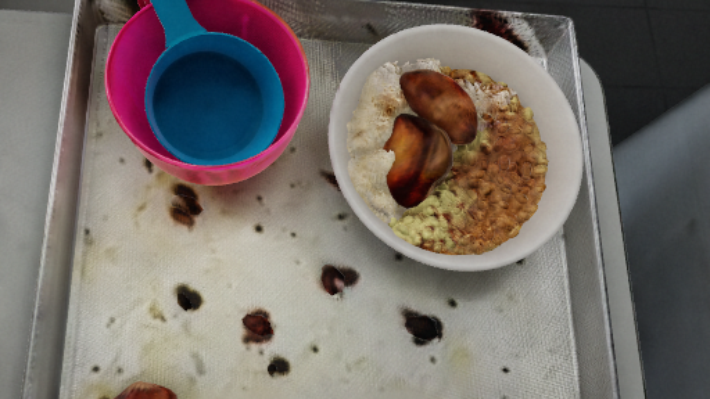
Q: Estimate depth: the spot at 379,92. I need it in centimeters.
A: I'd say 44.9 cm.
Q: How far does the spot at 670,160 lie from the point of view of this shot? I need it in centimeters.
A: The spot at 670,160 sits about 75.2 cm away.
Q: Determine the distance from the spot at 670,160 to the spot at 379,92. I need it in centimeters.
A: approx 46.5 cm
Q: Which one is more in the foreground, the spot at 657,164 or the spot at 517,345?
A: I'd say the spot at 517,345.
